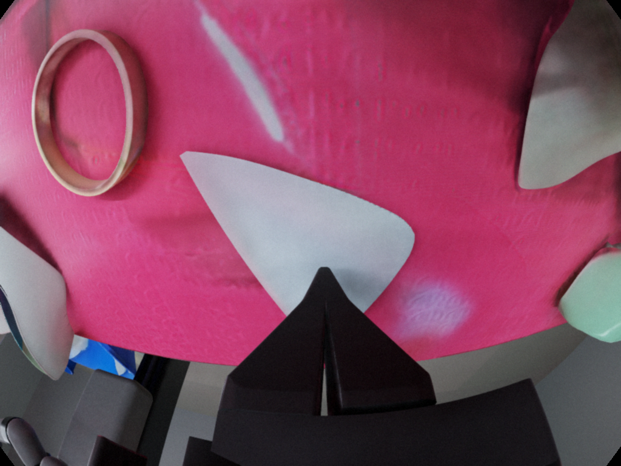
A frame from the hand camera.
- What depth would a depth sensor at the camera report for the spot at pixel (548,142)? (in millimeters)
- Around 78 mm.
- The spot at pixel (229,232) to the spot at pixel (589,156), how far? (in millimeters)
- Somewhere around 193 mm.
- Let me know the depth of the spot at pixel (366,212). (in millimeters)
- Its depth is about 112 mm.
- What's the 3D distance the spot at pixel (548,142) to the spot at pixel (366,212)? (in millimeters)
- They're about 97 mm apart.
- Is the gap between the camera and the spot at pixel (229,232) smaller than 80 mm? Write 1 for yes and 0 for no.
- 0
